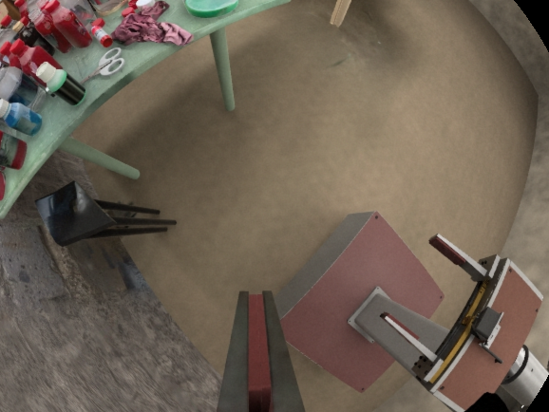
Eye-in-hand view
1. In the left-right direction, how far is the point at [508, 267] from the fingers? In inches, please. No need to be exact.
10 to the right
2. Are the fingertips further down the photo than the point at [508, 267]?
yes
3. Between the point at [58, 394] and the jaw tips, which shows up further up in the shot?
the jaw tips
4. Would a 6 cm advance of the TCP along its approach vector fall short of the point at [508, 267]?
no
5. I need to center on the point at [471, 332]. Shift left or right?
right
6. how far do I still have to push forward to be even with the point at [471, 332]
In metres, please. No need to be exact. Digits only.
0.02
